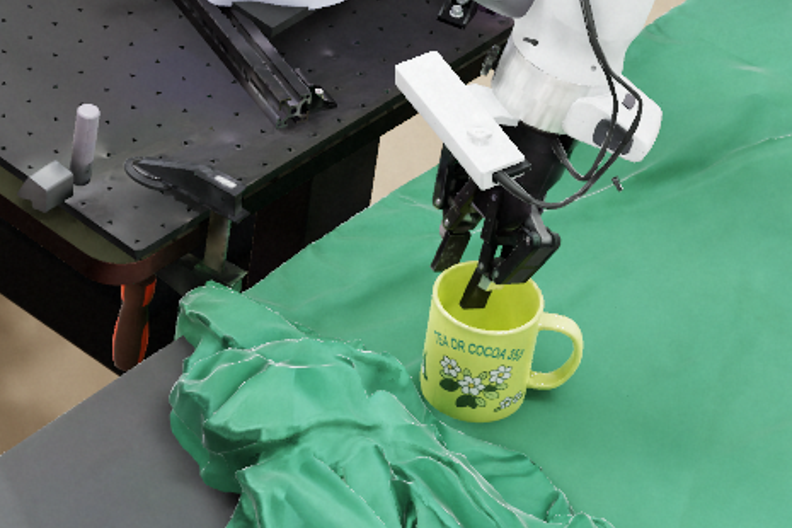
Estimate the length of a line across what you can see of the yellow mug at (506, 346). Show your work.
Physical span ≈ 12.2 cm
Edge pixels: (425, 334), (580, 357)
Span in pixels = √((580 - 425)² + (357 - 334)²) = 157 px
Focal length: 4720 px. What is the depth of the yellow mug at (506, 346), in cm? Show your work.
Depth = focal length · physical span / span in pixels = 4720 · 12.2 / 157 = 366.8 cm
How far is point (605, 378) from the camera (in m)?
3.710
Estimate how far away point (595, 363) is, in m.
3.723
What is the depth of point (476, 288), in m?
3.627
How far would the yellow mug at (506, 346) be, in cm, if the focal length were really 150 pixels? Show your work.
Depth = focal length · physical span / span in pixels = 150 · 12.2 / 157 = 11.7 cm
